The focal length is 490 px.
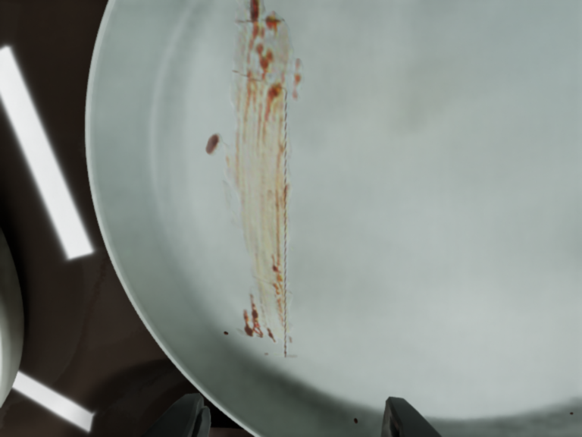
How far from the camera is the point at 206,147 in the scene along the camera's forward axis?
0.153 meters

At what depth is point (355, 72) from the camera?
0.128 m

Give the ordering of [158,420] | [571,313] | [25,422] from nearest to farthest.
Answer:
[158,420] → [571,313] → [25,422]

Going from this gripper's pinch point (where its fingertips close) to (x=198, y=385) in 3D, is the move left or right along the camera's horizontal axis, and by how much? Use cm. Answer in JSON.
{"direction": "left", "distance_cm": 3.2}

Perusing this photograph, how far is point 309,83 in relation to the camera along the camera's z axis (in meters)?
0.134

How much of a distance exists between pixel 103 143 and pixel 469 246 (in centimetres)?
11.0

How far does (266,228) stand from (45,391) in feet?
0.490

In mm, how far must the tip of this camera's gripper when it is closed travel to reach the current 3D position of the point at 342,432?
86

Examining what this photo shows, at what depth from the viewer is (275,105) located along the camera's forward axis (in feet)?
0.457

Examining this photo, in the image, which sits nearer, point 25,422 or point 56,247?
point 56,247

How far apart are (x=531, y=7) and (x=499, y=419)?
0.119 metres

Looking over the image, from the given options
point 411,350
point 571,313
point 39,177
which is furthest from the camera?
point 39,177

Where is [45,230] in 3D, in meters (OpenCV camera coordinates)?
(-0.100, 0.005, 0.200)

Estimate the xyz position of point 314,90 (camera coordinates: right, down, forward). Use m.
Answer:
(0.006, -0.035, 0.134)

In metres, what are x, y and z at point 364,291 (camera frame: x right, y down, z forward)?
(0.023, 0.023, 0.153)

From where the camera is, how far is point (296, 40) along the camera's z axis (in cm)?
13.0

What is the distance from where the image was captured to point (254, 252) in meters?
0.162

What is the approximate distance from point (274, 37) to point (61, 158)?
10.3cm

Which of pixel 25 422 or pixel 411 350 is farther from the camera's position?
pixel 25 422

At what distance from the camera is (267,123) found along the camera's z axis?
5.60 inches

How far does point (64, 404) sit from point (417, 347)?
0.167 metres

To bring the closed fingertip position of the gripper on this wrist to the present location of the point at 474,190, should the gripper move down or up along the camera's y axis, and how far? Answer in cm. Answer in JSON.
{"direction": "up", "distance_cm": 4.6}

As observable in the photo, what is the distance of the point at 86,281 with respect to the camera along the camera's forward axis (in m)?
0.200

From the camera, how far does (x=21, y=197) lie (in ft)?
0.653

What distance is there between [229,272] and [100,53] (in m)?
0.079

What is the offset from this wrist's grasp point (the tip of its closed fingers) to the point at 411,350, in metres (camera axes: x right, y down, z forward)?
(0.037, 0.003, 0.062)

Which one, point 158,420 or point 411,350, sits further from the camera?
point 411,350
